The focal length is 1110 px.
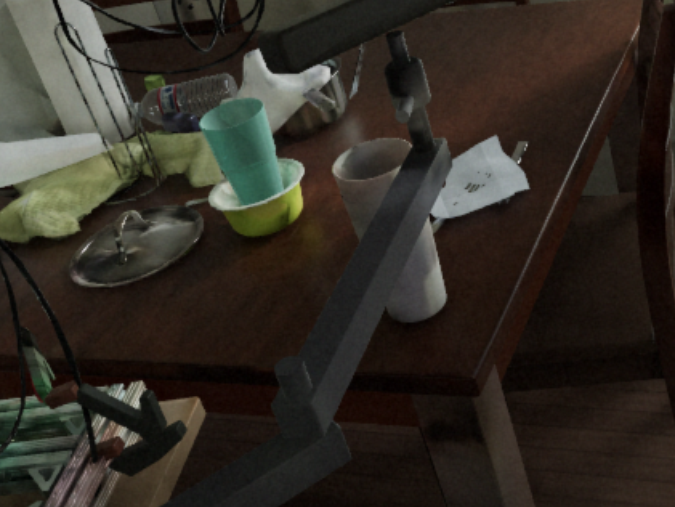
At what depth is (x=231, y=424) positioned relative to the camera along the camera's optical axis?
2475 millimetres

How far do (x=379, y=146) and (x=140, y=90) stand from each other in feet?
3.339

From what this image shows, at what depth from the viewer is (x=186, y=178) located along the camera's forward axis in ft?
5.760

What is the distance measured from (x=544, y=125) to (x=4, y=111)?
0.960m

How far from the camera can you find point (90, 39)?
6.144 ft

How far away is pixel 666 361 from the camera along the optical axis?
5.189 feet

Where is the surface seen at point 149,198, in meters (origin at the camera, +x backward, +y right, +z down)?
(-1.736, -0.282, -0.086)

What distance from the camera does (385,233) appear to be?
0.725m

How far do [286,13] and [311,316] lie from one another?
1.707 m

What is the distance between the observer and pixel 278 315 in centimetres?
136.2

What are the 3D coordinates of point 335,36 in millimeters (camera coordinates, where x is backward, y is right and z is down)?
(-722, -1, -142)

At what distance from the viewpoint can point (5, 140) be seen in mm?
1936

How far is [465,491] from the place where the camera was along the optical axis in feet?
4.269

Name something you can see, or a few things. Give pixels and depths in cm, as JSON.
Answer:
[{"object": "chair", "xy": [630, 321], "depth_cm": 161.4}, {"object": "teal cup", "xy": [234, 143], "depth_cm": 146.2}, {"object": "lime green bowl", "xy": [291, 206], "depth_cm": 151.6}]

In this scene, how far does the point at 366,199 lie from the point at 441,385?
0.212 meters
